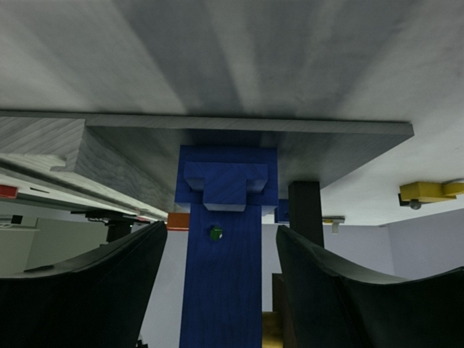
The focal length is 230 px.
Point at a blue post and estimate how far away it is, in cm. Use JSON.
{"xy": [227, 290], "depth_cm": 11.7}
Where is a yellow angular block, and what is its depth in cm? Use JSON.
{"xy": [419, 193], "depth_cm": 22.8}
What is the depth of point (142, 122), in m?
0.12
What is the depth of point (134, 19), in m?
0.07
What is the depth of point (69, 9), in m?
0.07
